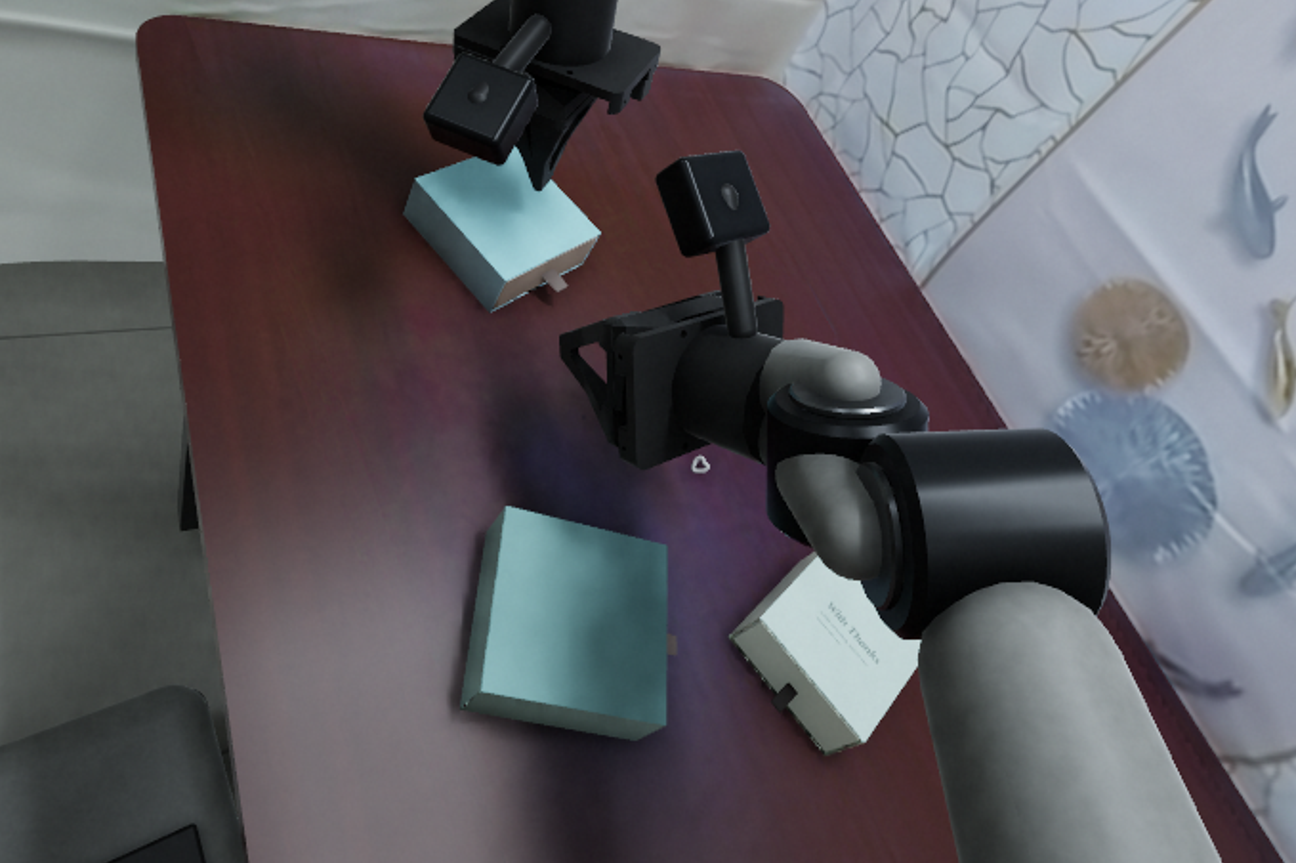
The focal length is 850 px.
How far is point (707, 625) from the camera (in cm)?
48.6
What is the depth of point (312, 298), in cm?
50.8
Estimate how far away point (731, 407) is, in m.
0.372
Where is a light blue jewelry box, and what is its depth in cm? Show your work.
Pixel: (598, 600)
Endpoints: (475, 607), (675, 640)
Apparent size = √((675 − 475)² + (640 − 607)²) = 203 px
True size ≈ 10.9 cm
Distance = focal length × true size ÷ apparent size = 850 × 10.9 ÷ 203 = 45.6 cm
